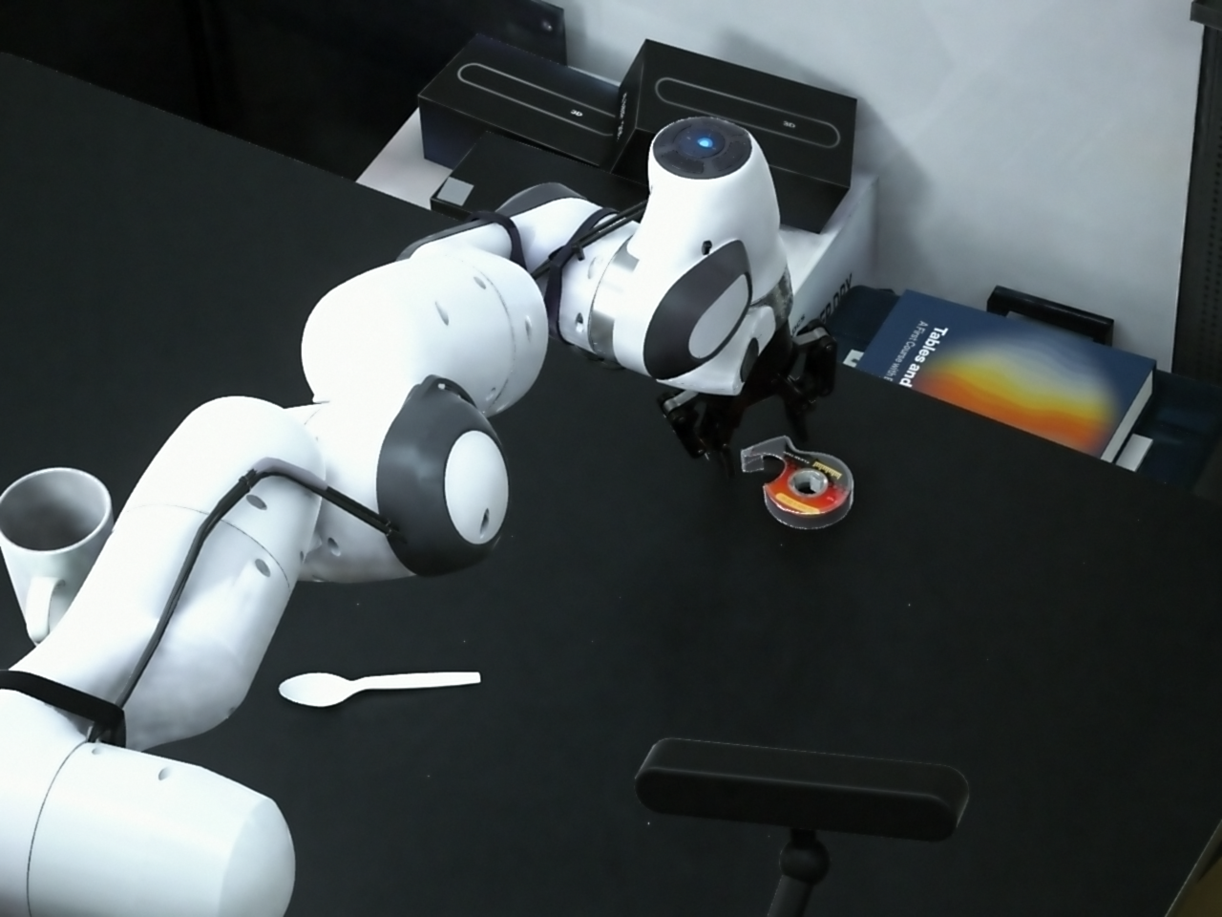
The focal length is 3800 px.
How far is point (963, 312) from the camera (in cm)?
335.8
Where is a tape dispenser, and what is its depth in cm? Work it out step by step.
Position in the image: (837, 493)
Opposite edges: (741, 461), (850, 508)
Size in the image = √((850 - 741)² + (508 - 461)²) = 119 px
Physical size ≈ 9.4 cm
Depth = focal length · physical size / size in the image = 3800 · 9.4 / 119 = 300.2 cm
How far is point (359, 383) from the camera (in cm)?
233.7
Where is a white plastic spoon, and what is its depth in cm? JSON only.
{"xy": [332, 693], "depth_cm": 277.4}
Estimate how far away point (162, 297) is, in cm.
307.3
